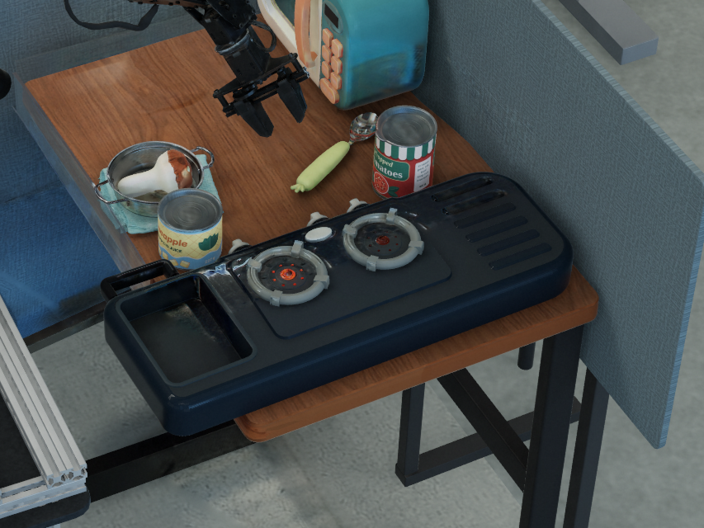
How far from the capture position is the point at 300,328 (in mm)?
2340

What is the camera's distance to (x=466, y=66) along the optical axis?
2.586 meters

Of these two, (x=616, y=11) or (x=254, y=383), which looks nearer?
(x=254, y=383)

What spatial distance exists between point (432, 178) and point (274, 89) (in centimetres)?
22.3

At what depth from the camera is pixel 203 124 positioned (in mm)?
2632

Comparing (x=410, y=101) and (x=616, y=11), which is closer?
(x=410, y=101)

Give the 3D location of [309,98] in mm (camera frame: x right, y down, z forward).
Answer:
(-48, -185, 2670)

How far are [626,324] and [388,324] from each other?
259mm

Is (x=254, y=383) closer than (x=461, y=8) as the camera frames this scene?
Yes

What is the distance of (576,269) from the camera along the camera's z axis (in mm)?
2488

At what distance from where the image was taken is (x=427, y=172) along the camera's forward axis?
2.532 metres

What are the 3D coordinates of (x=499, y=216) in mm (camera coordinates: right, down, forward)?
(153, -49, 2473)

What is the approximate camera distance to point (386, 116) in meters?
2.531

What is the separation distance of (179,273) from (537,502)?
50.9 centimetres

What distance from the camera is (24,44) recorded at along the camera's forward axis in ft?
8.973

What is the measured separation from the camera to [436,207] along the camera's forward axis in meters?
2.480

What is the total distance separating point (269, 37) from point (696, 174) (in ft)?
2.280
